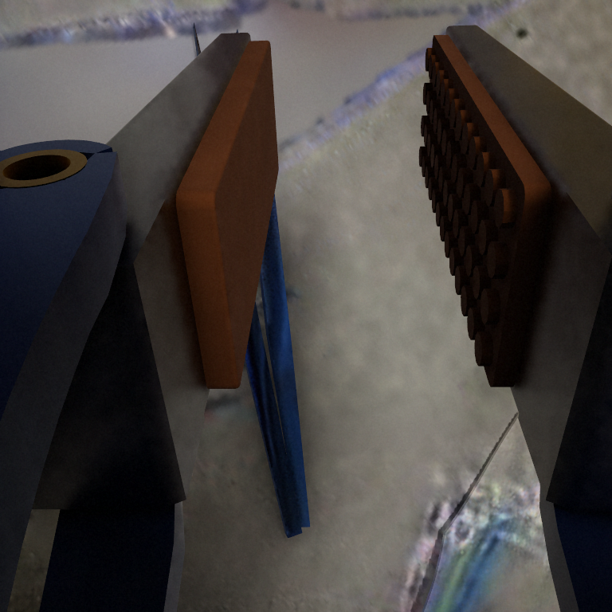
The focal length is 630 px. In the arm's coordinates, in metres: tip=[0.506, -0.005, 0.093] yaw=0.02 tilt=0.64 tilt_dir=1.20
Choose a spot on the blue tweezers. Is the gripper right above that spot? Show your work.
Blue tweezers: at (295, 493)
Where the gripper would land: (266, 188)
Offset right in the image ~ 0.007 m
Offset up in the image ~ -0.081 m
Image right, in the arm's axes = (cos(yaw), sin(yaw)) = (cos(0.02), sin(0.02)) = (1.000, 0.020)
Image up, in the arm's axes = (-sin(yaw), cos(yaw)) = (-0.020, 1.000)
Move = offset right * image right + offset up * image up = 0.007 * (1.000, 0.020) + (-0.081) * (-0.020, 1.000) = (0.009, -0.081) m
Target = tip + move = (0.506, -0.005) + (0.009, -0.081) = (0.515, -0.086) m
Distance to move = sqrt(0.009**2 + (-0.081)**2) = 0.081 m
Lined up (within 0.02 m)? 0.081 >= 0.02, so no
